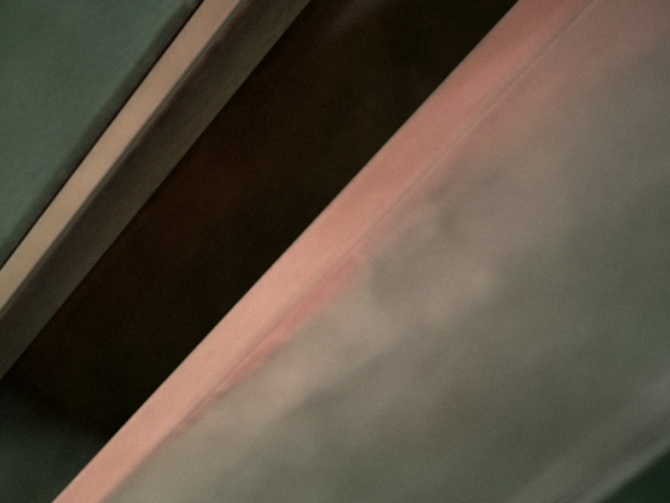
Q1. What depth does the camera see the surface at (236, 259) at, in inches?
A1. 30.8 in

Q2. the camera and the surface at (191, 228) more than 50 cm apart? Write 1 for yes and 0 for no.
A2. 1

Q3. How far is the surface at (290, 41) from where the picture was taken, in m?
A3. 0.690 m

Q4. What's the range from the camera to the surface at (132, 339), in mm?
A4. 818 mm

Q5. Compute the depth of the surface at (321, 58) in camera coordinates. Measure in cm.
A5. 69.9 cm

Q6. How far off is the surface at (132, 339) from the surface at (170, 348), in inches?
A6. 2.1 in

